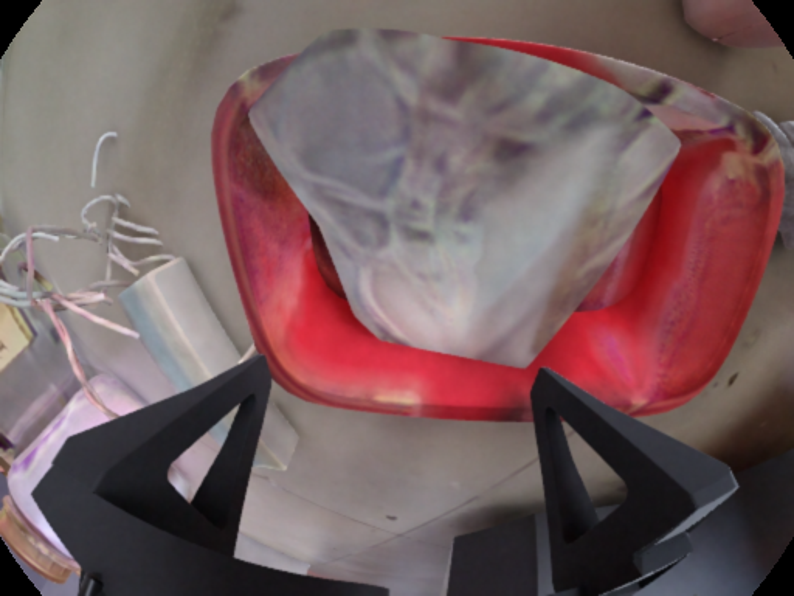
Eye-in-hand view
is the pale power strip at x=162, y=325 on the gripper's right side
no
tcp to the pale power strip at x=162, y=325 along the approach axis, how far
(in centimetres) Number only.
4.6
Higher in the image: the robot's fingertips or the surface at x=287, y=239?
the surface at x=287, y=239
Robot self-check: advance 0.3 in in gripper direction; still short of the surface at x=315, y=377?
yes
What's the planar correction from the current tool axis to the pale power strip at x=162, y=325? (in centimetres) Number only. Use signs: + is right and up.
-15.1, -1.7
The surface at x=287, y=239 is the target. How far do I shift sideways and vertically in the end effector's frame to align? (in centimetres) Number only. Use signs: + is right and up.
-5.2, 3.5
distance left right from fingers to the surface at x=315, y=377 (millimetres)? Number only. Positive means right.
-39
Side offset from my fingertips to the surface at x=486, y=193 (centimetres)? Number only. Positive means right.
2.3
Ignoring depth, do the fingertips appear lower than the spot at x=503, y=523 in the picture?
no
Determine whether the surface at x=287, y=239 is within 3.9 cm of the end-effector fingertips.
no
